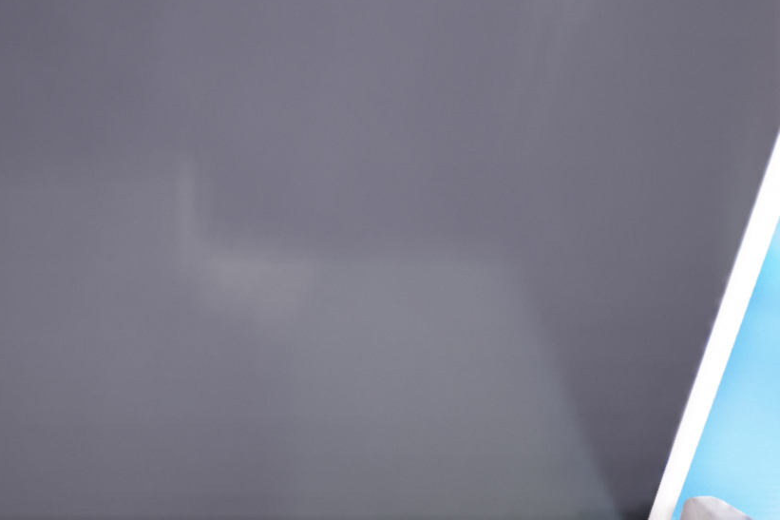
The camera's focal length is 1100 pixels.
[INFO] pixel (x=769, y=256) target offset from the fingertips (centimetres; positive means right and down and forward): 5.1, -3.0, 0.5
